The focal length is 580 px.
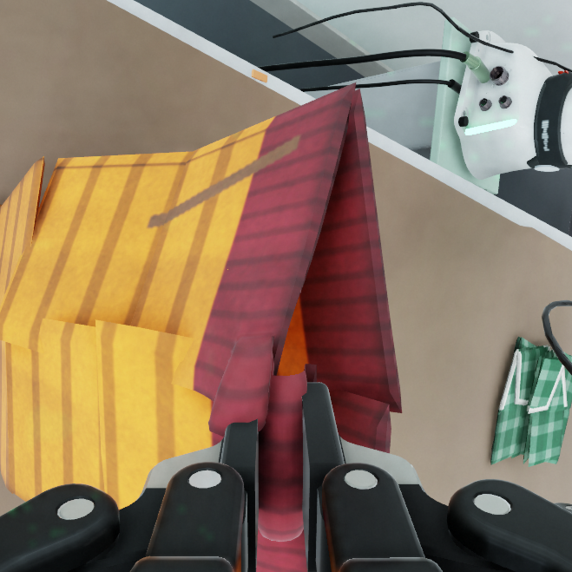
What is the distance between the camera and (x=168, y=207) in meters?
0.20

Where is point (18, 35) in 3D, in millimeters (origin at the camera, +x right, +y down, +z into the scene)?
(-148, -139, 322)

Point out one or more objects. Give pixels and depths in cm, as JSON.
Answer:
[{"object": "shirt", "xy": [522, 400], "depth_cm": 83.0}]

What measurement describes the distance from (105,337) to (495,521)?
0.434ft

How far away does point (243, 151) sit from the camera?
179 mm

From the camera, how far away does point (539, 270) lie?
34.58 inches

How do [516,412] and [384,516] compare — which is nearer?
[384,516]

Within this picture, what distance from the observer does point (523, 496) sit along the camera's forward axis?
0.09 metres

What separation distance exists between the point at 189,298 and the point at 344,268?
0.05 meters

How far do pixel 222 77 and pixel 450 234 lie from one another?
0.36 m

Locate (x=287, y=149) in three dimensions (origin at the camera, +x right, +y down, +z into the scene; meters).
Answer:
(0.000, -0.038, 0.161)

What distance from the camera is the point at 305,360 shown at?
17.5 centimetres

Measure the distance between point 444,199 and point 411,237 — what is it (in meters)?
0.08

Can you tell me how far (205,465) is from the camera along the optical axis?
9.2 cm

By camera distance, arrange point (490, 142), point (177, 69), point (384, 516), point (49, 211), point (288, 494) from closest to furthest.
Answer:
point (384, 516) → point (288, 494) → point (49, 211) → point (177, 69) → point (490, 142)

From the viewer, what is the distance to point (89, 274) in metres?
0.21

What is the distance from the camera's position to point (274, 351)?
5.13 inches

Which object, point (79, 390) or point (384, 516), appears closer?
point (384, 516)
